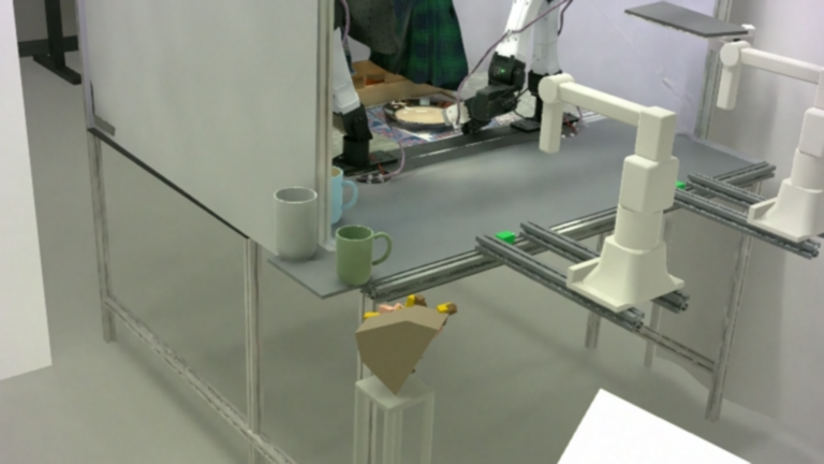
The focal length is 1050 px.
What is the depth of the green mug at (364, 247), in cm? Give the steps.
True size ~ 10.2 cm
Edges: (364, 226), (364, 283)
Size in pixels = 283 - 226 = 57 px
Distance from the camera = focal length * true size / size in pixels = 1050 * 10.2 / 57 = 187.9 cm
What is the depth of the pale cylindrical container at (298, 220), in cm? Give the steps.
True size ~ 13.9 cm
Edges: (295, 186), (295, 259)
Size in pixels = 259 - 186 = 73 px
Distance from the camera = focal length * true size / size in pixels = 1050 * 13.9 / 73 = 199.9 cm
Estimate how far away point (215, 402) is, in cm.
262.1
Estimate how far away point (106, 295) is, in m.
3.104
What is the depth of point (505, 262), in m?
1.997
